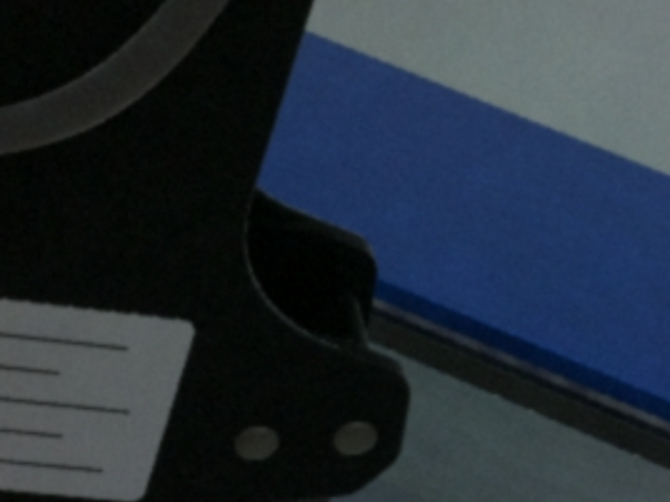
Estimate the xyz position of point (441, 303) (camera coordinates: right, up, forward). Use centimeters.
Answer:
(1.8, -0.9, 45.5)

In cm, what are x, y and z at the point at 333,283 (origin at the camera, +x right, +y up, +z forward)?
(0.0, -0.4, 29.4)

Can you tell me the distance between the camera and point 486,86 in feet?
2.358

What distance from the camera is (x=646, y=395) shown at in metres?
0.445

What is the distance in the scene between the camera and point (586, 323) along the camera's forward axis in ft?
1.513

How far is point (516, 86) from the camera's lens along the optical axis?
28.13 inches

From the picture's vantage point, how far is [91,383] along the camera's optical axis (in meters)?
0.269

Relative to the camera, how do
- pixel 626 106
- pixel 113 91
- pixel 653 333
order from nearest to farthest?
1. pixel 113 91
2. pixel 653 333
3. pixel 626 106

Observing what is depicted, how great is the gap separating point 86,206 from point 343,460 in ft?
0.142

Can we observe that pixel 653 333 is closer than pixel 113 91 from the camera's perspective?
No

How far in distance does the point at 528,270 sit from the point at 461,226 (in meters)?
0.017

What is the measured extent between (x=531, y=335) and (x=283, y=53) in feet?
0.685

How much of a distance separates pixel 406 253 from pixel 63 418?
20.1 centimetres

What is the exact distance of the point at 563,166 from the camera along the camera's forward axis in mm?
519

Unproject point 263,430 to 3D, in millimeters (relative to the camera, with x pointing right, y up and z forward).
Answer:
(-7, -18, 277)

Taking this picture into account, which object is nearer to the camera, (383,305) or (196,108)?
(196,108)

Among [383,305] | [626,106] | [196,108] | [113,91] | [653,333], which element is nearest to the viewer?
[113,91]

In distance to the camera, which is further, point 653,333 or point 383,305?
point 383,305

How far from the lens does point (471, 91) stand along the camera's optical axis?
0.721 m

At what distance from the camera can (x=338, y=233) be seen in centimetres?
29.2

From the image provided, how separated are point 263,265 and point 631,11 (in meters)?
0.415

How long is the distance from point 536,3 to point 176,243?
0.454 metres

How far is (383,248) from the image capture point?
0.468 m
